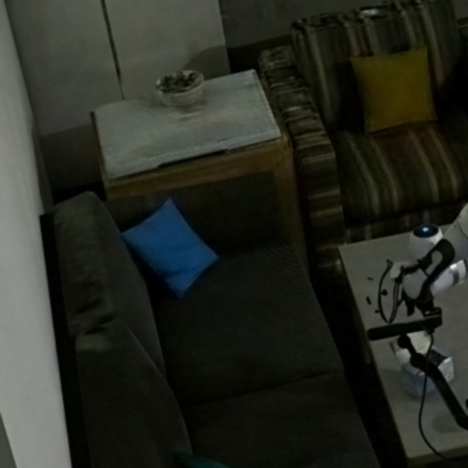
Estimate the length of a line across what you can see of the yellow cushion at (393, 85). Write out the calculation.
True span ≈ 24.6 cm
Edges: (388, 54), (400, 124)
Span in the image = √((400 − 388)² + (124 − 54)²) = 71 px
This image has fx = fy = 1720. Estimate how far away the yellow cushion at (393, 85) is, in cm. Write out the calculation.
Distance from the camera = focal length × true span / span in the image = 1720 × 24.6 / 71 = 595.9 cm
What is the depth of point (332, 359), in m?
4.97
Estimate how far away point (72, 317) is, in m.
4.75
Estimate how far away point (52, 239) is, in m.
5.21
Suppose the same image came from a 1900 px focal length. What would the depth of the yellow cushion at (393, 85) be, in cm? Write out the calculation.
Distance from the camera = focal length × true span / span in the image = 1900 × 24.6 / 71 = 658.3 cm
